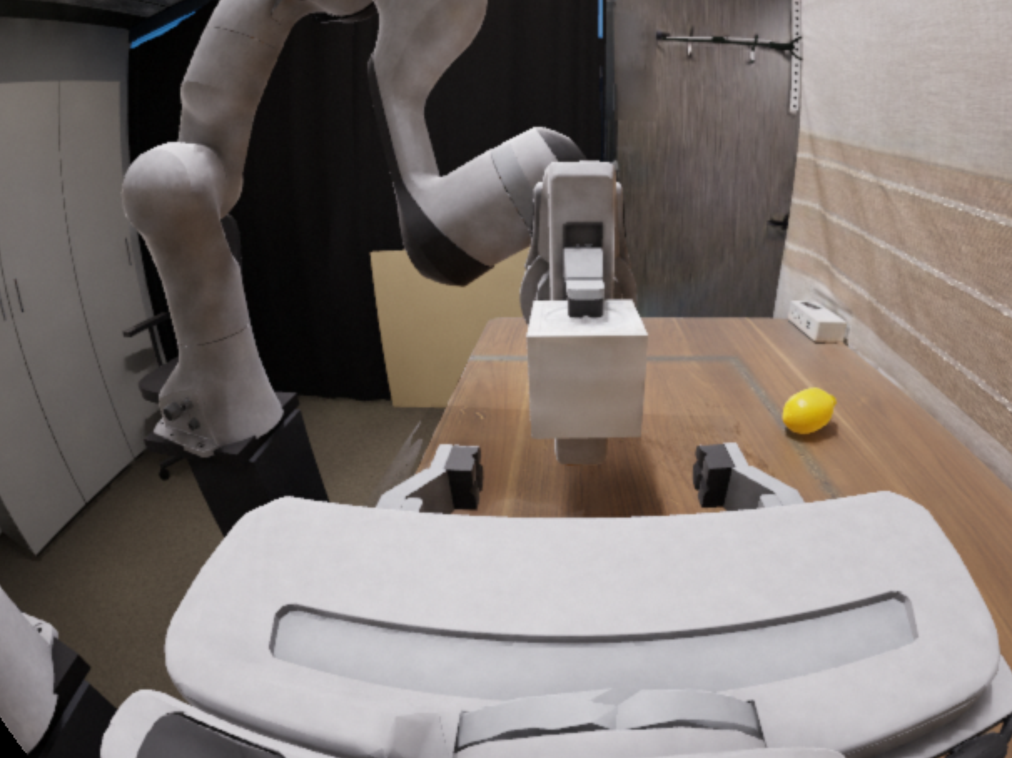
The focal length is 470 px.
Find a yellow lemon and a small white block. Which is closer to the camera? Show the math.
Yellow lemon: at (810, 403), depth ≈ 54.1 cm
Small white block: at (608, 361), depth ≈ 20.9 cm
Compare the depths: 20.9 < 54.1
Closer to the camera: small white block
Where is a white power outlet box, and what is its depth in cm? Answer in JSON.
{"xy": [825, 321], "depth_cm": 83.9}
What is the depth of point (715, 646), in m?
0.08
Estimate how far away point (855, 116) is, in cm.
73.4
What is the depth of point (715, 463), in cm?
15.1
